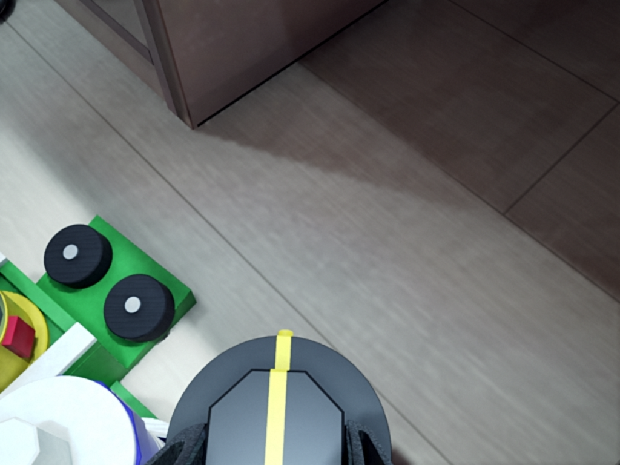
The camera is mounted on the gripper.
1. distance from camera to pixel (69, 263)?
43.6 cm
2. How far off is pixel (385, 2) from whoever took this picture?
64.6 cm
3. From the viewpoint of this shot, is pixel (509, 186) under 29 cm away? (yes/no)
No
4. How much is the distance from pixel (509, 186) to pixel (103, 264)?
36.3 cm
